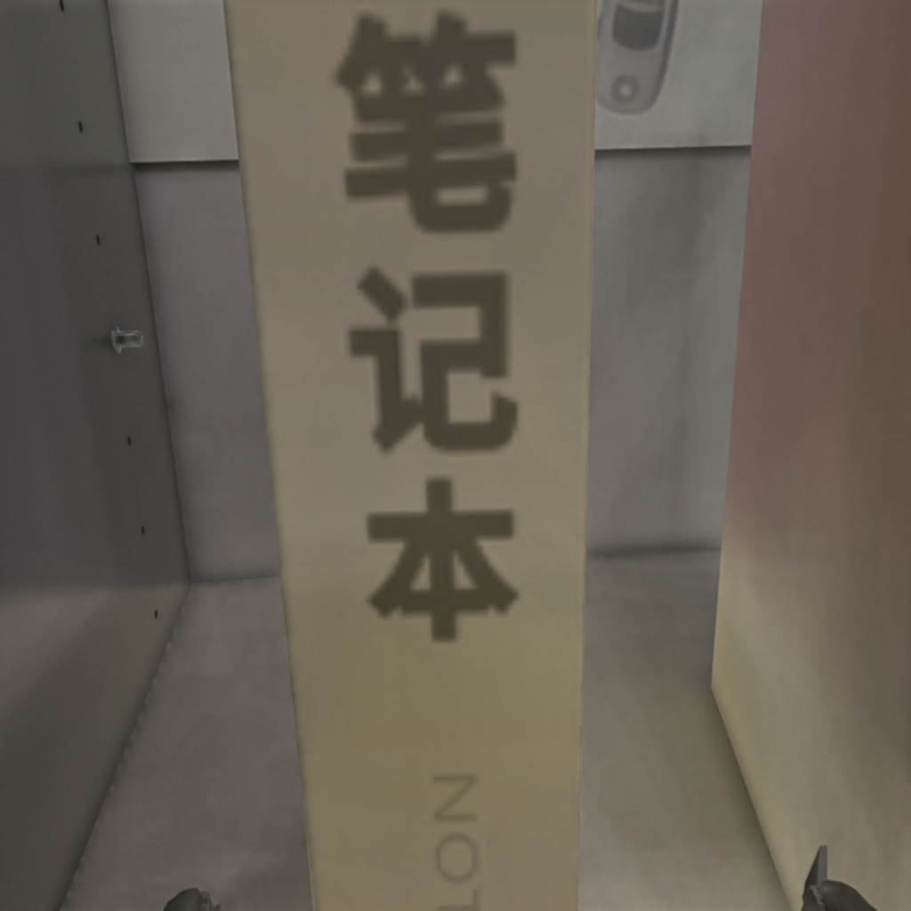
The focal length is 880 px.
How far ahead, along the approach direction, is the point at <122, 318> from the gripper fingers? Round it.

0.21 m

lateral offset of the point at <122, 318> from the gripper fingers? Round it.

0.12 m left

lateral delta fingertips to the point at <898, 366>
Round it.

0.06 m right

For a student exercise: find the displacement, in the gripper frame, from the fingertips to the point at <568, 575>. Round it.

0.01 m right, 0.04 m up, 0.01 m forward

Which way, up or down in the wrist camera picture, should the jaws move so they point straight at the point at <898, 366>?

Up

What distance along the pointing axis separates the jaws from the point at <898, 366>? Round it.

0.07 m

